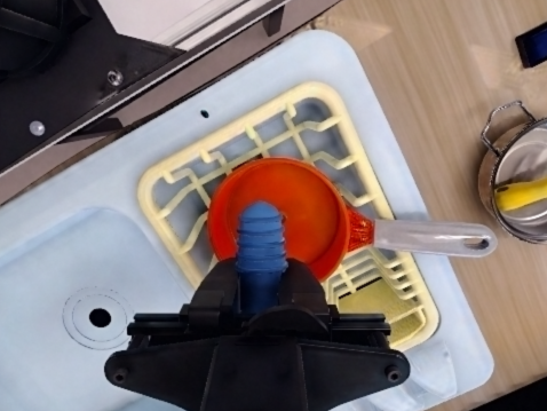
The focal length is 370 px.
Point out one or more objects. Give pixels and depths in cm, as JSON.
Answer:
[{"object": "yellow dish rack", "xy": [347, 129], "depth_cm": 21.1}, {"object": "knife", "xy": [502, 195], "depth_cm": 29.4}]

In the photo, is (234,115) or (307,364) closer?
(307,364)

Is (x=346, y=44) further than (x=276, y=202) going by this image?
No

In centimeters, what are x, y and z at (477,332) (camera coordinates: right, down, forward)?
(14.0, 8.7, 25.4)

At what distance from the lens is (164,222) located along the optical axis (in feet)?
0.73

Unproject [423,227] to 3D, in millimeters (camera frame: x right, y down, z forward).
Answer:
(86, 12, 212)

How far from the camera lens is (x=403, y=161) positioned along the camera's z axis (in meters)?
0.22

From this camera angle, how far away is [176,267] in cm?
23.7

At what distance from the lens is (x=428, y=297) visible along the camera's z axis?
24.2 centimetres

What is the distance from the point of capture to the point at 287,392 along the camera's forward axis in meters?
0.10

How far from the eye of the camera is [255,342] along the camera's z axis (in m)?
0.12

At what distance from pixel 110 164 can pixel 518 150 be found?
31.2 cm

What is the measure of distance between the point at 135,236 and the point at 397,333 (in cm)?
20.9

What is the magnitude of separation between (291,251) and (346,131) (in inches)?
3.77

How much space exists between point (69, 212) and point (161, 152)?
0.07 metres

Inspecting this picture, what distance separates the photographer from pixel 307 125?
244mm

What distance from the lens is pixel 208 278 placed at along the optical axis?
0.16 m

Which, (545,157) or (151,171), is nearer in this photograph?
(151,171)
